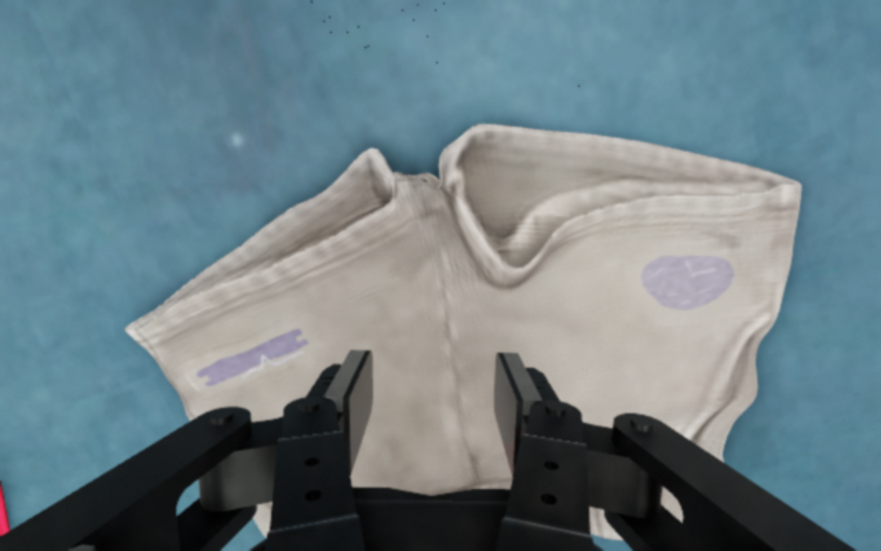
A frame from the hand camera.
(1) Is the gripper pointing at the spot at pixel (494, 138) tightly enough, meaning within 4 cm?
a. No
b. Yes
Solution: a.
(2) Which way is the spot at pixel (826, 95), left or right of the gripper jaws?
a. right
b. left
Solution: a.
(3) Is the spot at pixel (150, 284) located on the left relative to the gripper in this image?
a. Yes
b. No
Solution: a.
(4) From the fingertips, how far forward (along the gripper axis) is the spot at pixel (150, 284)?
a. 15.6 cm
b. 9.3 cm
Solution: a.
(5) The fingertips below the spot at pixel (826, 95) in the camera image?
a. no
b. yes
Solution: b.
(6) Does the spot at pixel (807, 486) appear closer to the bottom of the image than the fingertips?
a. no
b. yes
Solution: b.
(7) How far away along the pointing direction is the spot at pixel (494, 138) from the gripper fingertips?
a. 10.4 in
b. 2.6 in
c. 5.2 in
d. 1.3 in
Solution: c.
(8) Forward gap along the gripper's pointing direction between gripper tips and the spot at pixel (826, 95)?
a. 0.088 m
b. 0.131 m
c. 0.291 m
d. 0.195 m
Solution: b.
